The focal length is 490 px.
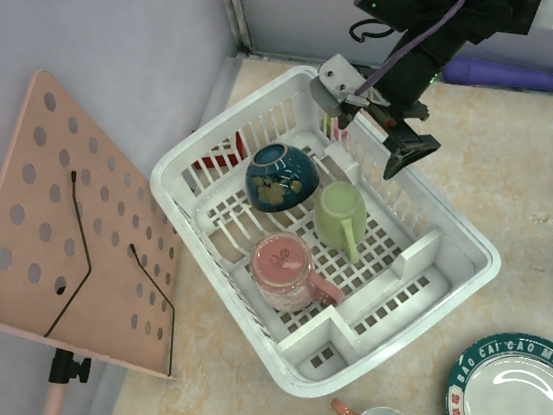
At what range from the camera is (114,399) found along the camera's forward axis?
2.455ft

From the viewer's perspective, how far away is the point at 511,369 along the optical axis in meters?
0.681

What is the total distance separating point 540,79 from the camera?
91.1 cm

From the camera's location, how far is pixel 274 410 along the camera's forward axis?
2.339 feet

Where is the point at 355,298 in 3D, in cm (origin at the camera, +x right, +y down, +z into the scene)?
(11.6, 13.3, 72.4)

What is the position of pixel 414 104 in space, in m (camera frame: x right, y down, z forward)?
(0.157, -0.118, 0.564)

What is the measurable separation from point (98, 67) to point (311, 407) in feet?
1.793

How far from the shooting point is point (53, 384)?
0.583 m

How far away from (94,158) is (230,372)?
37.1 cm

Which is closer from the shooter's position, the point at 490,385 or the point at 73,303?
the point at 73,303

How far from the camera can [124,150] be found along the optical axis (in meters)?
0.717

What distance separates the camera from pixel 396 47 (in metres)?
0.530

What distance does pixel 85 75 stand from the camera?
608mm

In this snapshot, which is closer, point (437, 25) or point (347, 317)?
point (437, 25)

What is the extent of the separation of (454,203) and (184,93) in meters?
0.495

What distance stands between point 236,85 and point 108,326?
548 mm

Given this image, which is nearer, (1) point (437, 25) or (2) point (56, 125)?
(1) point (437, 25)
